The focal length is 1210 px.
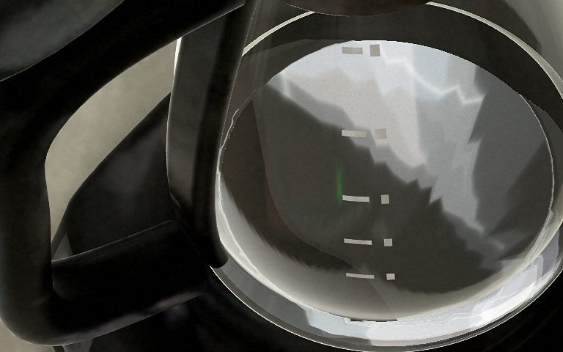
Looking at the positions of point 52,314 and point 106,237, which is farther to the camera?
point 106,237

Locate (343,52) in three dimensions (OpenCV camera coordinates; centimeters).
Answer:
(1.5, -2.9, 28.5)

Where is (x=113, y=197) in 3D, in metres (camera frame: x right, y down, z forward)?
(-0.057, 0.007, 0.411)

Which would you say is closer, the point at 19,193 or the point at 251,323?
the point at 19,193

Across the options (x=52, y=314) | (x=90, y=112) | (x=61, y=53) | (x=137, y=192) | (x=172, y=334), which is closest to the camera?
(x=61, y=53)

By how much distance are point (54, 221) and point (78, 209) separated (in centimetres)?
5.3

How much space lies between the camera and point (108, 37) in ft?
0.865

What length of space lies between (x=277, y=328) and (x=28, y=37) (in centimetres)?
16.1

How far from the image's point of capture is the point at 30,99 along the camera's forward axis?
0.871 ft

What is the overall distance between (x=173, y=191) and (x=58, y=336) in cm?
5.3

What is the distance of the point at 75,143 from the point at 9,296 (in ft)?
0.550

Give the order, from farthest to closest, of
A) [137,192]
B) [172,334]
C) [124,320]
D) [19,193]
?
1. [137,192]
2. [172,334]
3. [124,320]
4. [19,193]

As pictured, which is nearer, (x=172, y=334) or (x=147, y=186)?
(x=172, y=334)

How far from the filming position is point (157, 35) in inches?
10.61

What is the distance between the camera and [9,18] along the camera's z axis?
257mm

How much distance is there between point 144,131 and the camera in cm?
42.3

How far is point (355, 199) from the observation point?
313 millimetres

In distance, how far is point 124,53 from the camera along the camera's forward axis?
10.54 inches

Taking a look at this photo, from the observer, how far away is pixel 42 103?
266 millimetres

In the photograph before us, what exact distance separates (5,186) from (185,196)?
0.249 feet

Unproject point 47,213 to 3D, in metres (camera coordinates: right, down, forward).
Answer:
(-0.058, 0.009, 0.300)

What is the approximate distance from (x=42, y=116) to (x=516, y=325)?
17.7 cm

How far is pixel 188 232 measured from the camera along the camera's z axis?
36.9 centimetres
